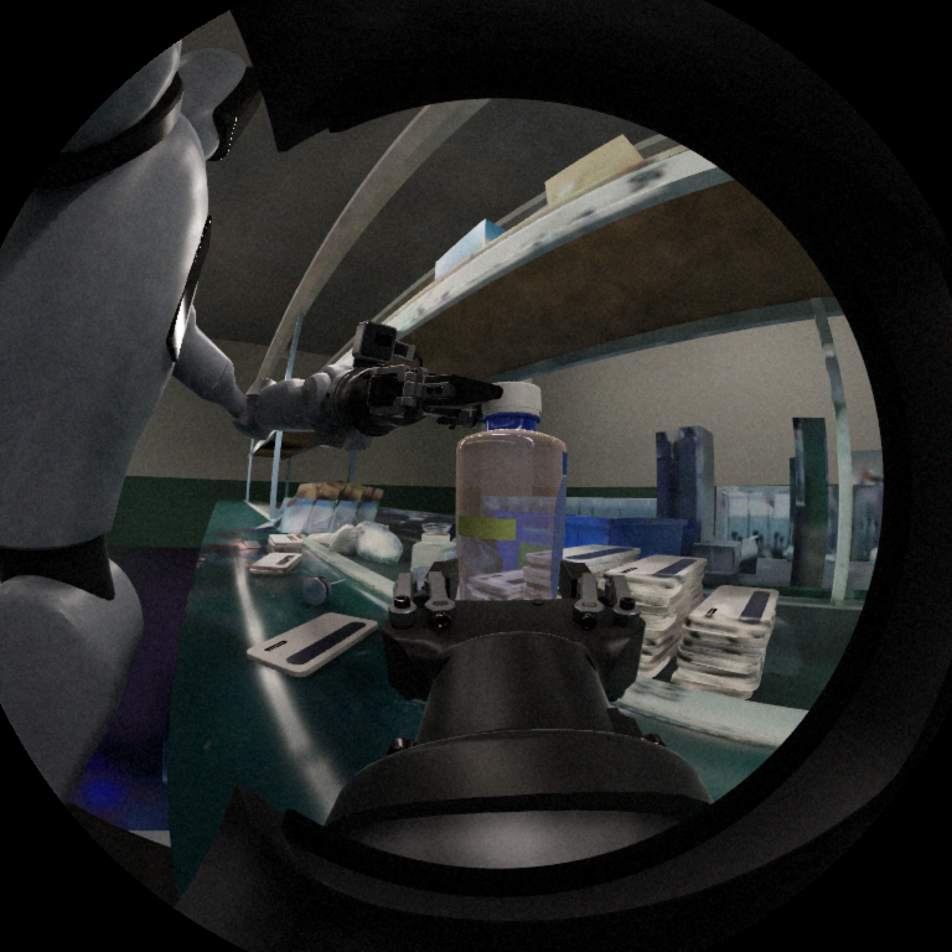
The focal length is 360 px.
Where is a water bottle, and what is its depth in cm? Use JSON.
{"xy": [492, 464], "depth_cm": 18.9}
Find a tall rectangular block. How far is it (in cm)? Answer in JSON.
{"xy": [811, 565], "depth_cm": 49.0}
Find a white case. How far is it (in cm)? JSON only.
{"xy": [669, 568], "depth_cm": 34.8}
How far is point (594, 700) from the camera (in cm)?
6.3
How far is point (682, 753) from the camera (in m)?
0.16
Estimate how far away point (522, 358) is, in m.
0.92
